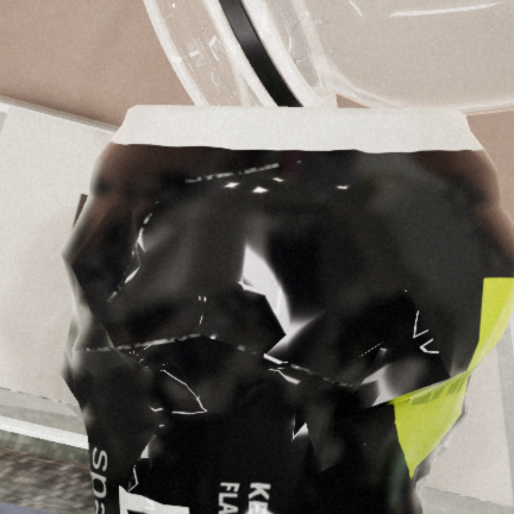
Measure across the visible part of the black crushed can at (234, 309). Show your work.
True size ≈ 5.4 cm
Opposite edges: (72, 308), (511, 313)
Size in the image = sqrt((511 - 72)^2 + (313 - 308)^2) = 439 px
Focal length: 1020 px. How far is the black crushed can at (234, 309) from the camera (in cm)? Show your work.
Depth = focal length * true size / size in the image = 1020 * 5.4 / 439 = 12.5 cm
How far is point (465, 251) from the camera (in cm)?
12.2
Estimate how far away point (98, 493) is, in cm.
14.0
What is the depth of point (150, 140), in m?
0.127
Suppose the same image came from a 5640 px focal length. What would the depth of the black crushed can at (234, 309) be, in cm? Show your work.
Depth = focal length * true size / size in the image = 5640 * 5.4 / 439 = 69.4 cm
